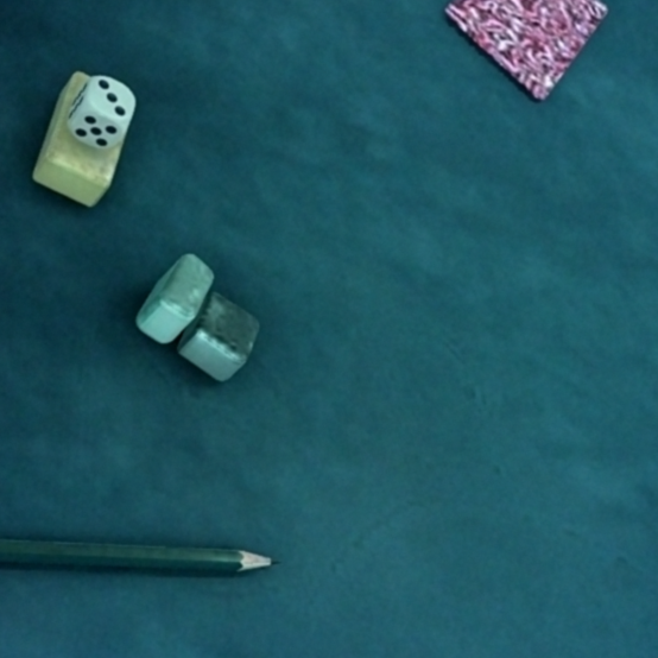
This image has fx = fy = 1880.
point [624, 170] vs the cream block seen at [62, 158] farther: point [624, 170]
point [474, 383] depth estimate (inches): 27.7
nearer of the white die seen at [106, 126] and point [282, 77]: white die seen at [106, 126]
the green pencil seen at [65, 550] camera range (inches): 22.5
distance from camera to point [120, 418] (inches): 24.2
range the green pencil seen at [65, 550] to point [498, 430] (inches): 7.6
